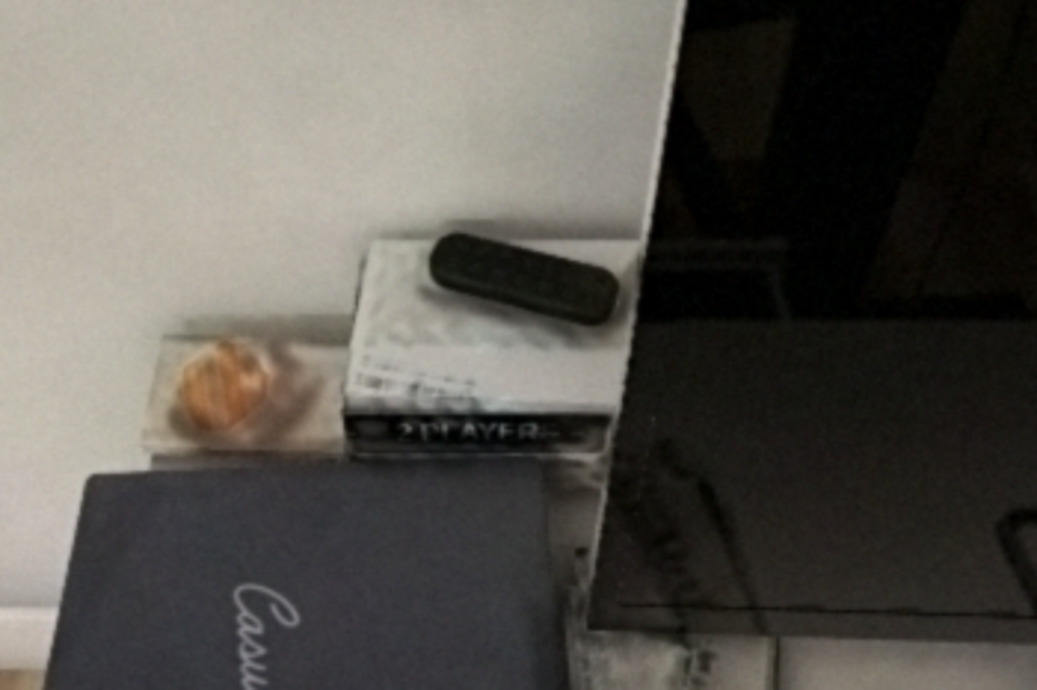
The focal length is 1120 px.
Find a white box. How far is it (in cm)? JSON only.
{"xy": [567, 460], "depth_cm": 64.9}
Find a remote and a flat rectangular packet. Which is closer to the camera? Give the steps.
Remote: pixel (531, 279), depth ≈ 64.8 cm
Flat rectangular packet: pixel (617, 682), depth ≈ 56.8 cm
Comparison: 56.8 < 64.8
Answer: flat rectangular packet
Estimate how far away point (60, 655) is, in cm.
59.8
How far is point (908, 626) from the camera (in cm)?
55.2
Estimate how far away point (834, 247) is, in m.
0.363
